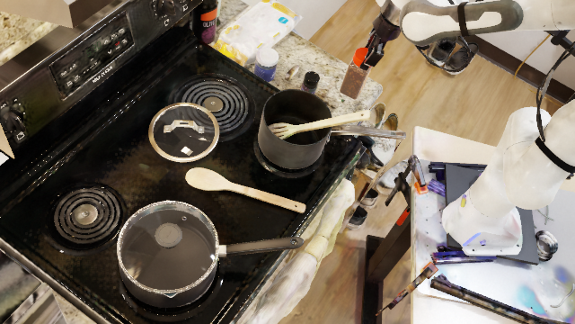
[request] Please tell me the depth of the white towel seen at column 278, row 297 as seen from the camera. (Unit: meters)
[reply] About 1.31 meters from the camera.
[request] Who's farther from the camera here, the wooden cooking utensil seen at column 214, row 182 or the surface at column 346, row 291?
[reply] That's the surface at column 346, row 291.
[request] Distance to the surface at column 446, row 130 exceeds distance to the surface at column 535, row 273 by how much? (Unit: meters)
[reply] Looks like 1.32 meters.
